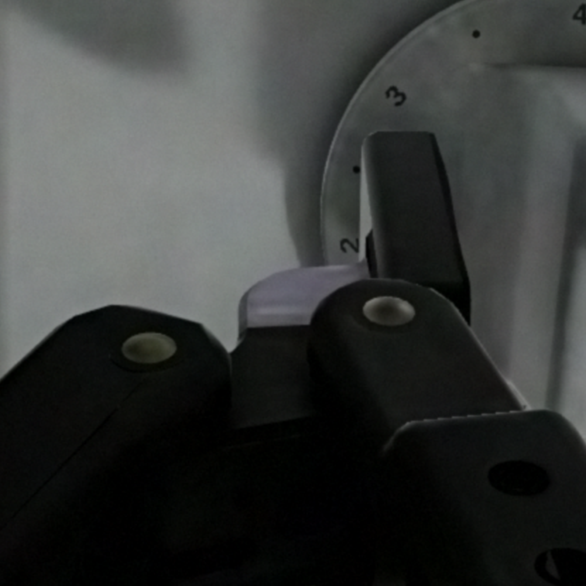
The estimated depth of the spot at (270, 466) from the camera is 123mm.
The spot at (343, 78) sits 196mm from the camera.
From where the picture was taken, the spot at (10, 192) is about 201mm away.
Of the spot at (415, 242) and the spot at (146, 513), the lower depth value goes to the spot at (146, 513).
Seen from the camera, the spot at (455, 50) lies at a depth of 188mm.
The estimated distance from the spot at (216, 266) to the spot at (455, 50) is 40mm.
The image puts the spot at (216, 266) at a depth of 204mm.
